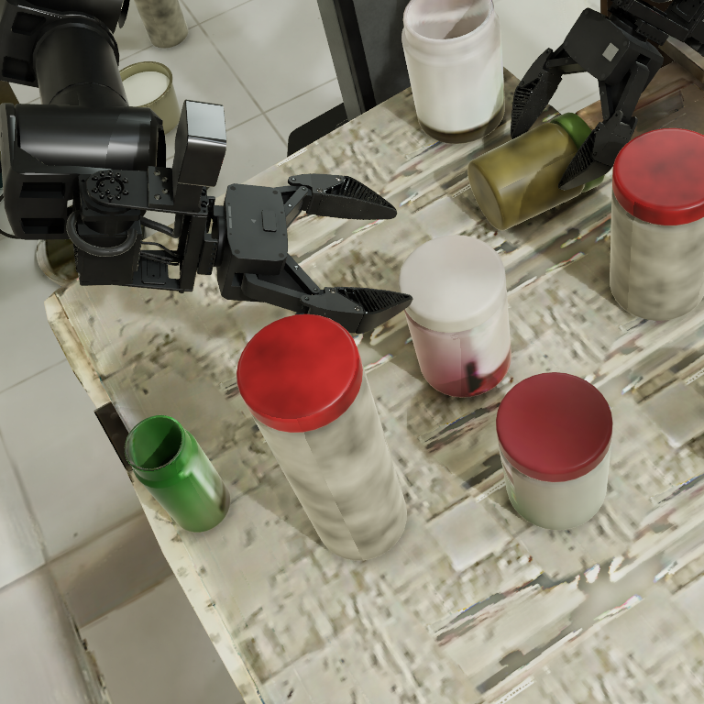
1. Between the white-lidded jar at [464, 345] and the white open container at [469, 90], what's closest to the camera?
The white-lidded jar.
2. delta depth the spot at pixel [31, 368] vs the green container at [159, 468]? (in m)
Approximately 1.231 metres.
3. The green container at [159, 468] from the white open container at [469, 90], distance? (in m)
Approximately 0.531 metres.
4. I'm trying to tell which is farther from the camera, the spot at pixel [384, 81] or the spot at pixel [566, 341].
The spot at pixel [384, 81].
